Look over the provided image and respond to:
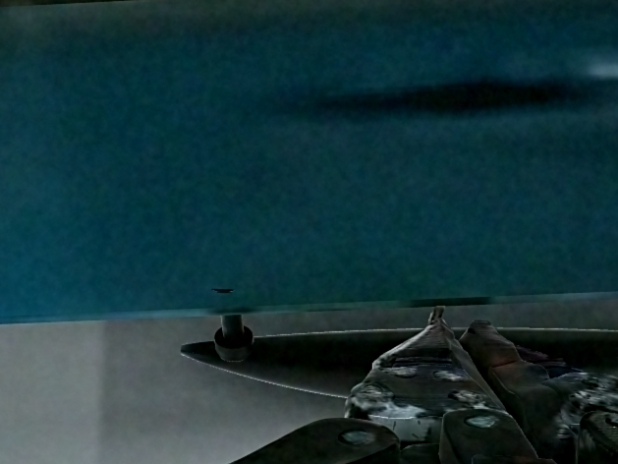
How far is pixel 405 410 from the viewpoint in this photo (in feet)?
0.413

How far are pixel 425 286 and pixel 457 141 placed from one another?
0.054m

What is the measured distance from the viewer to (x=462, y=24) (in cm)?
26.4

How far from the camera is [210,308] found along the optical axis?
0.187m

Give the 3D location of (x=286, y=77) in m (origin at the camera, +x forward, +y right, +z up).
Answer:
(0.248, -0.007, 0.048)

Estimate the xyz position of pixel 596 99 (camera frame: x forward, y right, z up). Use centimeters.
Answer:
(23.4, 8.3, 3.8)

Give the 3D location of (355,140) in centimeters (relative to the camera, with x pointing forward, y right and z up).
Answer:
(22.6, 1.3, 2.6)

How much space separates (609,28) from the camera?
0.851 ft

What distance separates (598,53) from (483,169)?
67mm

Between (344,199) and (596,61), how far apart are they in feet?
0.318

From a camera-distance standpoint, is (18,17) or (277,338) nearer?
(277,338)

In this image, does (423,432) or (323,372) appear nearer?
(423,432)

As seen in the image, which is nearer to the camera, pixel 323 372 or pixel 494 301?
pixel 494 301

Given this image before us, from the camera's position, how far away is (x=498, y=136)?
8.85 inches

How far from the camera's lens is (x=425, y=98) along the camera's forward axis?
238 millimetres

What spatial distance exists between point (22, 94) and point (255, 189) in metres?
0.087

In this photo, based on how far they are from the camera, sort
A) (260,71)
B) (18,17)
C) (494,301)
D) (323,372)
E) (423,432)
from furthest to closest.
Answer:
(18,17) > (260,71) > (323,372) > (494,301) > (423,432)

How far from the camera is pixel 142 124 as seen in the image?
0.770 feet

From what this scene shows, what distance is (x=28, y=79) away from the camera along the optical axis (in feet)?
0.830

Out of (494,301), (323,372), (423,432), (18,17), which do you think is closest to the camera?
(423,432)

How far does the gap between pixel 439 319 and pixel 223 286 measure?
0.051 m

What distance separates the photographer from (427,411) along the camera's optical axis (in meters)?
0.127
